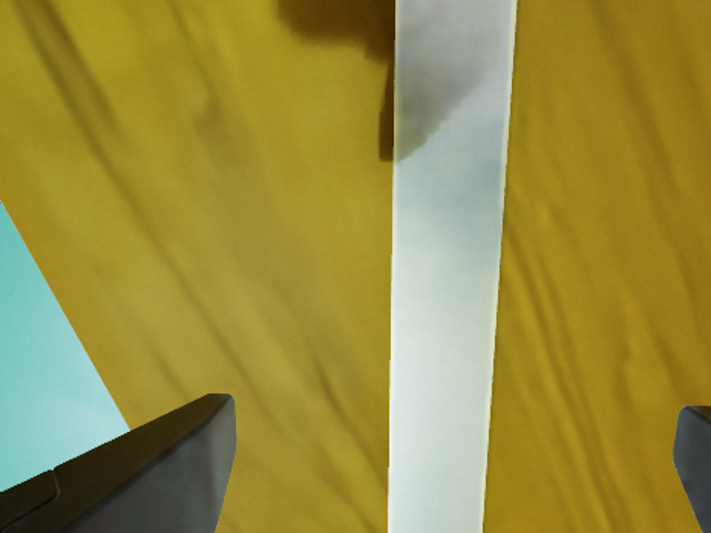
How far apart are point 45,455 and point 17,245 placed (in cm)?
17.6

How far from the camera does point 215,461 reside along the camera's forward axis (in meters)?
0.096

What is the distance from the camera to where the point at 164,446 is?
3.22 inches

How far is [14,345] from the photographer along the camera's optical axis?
50.2 cm

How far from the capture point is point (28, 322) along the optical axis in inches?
19.50

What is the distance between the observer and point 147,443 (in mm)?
83

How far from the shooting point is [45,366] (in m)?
0.507

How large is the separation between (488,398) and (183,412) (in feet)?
0.315

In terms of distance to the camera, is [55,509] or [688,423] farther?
[688,423]

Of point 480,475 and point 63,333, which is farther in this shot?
point 63,333

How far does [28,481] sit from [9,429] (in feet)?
1.716

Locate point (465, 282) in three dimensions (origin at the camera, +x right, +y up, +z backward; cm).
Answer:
(2.7, -0.4, -16.0)

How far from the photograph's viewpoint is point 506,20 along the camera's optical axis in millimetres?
143

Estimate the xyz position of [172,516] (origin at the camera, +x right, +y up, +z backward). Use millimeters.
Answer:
(-23, -31, -82)

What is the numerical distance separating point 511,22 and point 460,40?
0.012 meters

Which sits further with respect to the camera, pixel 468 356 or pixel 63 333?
pixel 63 333

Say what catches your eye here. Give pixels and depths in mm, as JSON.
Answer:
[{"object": "ruler", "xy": [434, 398], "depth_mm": 170}]

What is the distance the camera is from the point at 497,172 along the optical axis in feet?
0.499
